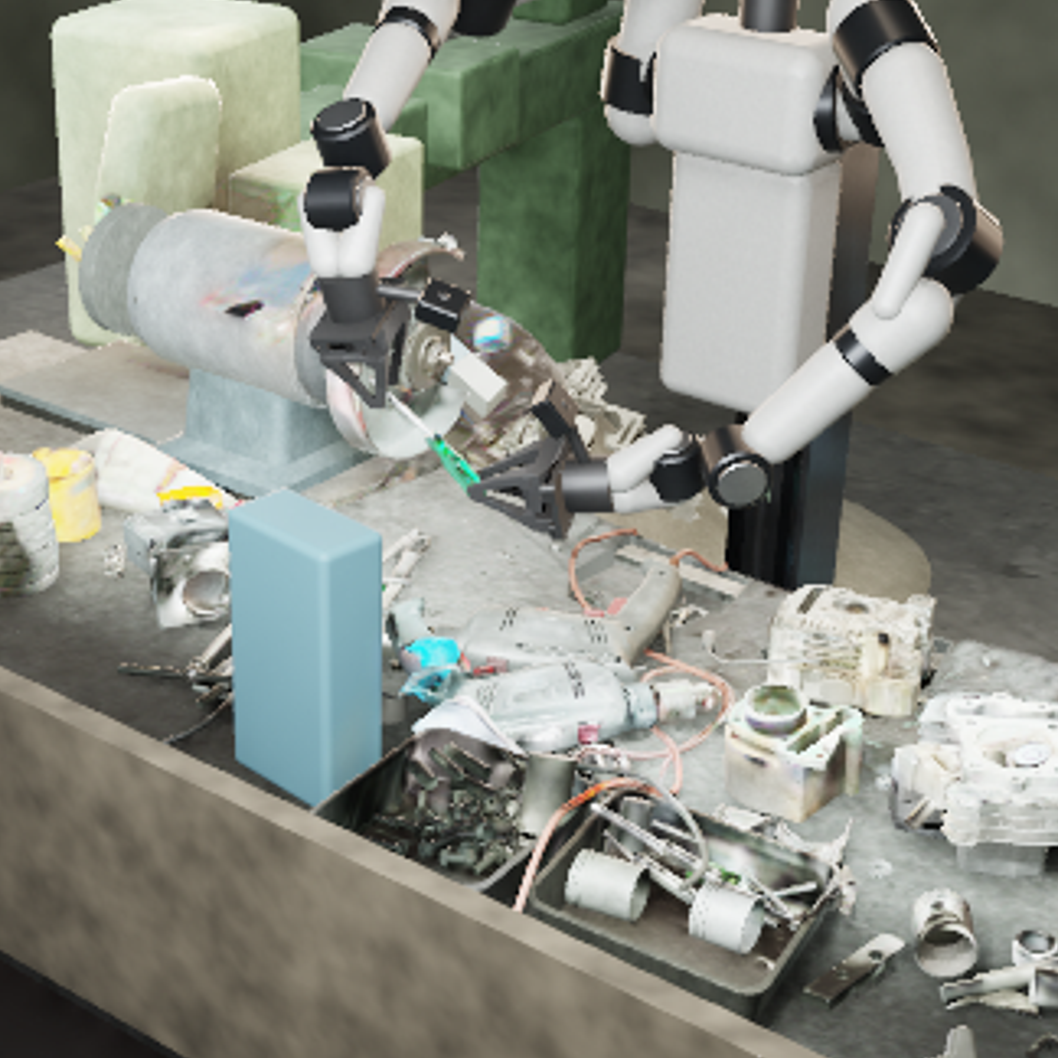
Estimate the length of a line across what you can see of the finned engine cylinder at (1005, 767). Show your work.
Physical size ≈ 15.0 cm
Edge pixels: (992, 874), (1015, 696)
Size in the image = √((1015 − 992)² + (874 − 696)²) = 179 px
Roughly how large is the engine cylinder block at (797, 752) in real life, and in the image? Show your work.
Physical size ≈ 11.8 cm
Edge pixels: (725, 752), (862, 752)
Size in the image = 862 − 725 = 137 px
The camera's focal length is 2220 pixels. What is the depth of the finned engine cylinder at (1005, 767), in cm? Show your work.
Depth = focal length × physical size ÷ size in the image = 2220 × 15.0 ÷ 179 = 186.0 cm
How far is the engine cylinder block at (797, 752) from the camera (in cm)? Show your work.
Depth = focal length × physical size ÷ size in the image = 2220 × 11.8 ÷ 137 = 191.2 cm
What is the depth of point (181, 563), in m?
2.174
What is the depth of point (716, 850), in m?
1.852
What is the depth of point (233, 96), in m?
3.484
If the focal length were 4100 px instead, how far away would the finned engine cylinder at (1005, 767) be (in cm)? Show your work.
Depth = focal length × physical size ÷ size in the image = 4100 × 15.0 ÷ 179 = 343.6 cm
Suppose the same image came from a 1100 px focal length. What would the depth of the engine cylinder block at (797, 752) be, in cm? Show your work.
Depth = focal length × physical size ÷ size in the image = 1100 × 11.8 ÷ 137 = 94.7 cm
